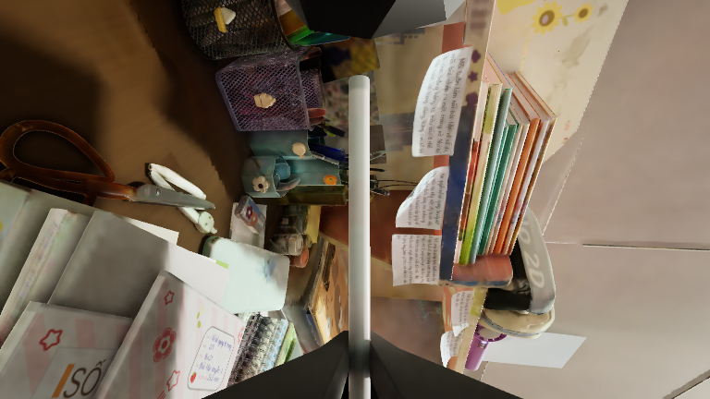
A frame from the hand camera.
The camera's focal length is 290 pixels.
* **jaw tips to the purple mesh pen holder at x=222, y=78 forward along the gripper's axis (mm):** 229
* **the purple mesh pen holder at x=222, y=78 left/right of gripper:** left
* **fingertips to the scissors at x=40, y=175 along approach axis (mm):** 64
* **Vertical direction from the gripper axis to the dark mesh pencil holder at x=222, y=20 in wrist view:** up
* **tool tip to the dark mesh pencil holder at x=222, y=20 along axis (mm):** 173
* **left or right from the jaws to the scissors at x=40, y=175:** left
